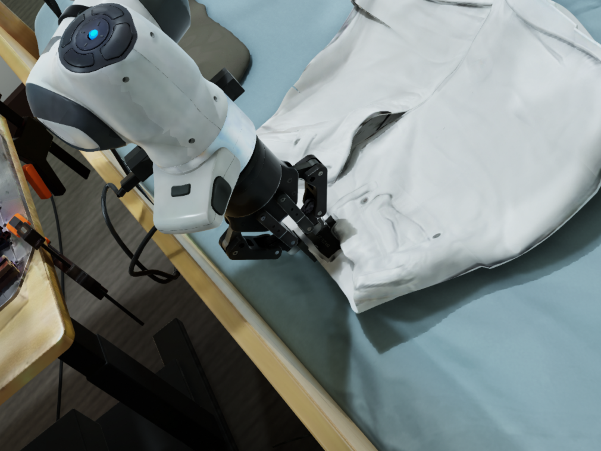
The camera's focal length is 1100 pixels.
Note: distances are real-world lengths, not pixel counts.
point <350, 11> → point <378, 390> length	55.4cm
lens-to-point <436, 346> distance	101.7cm
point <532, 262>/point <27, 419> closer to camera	point <532, 262>
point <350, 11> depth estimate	138.2cm
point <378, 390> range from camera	102.2cm
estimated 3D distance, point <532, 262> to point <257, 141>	28.2cm
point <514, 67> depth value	110.9cm
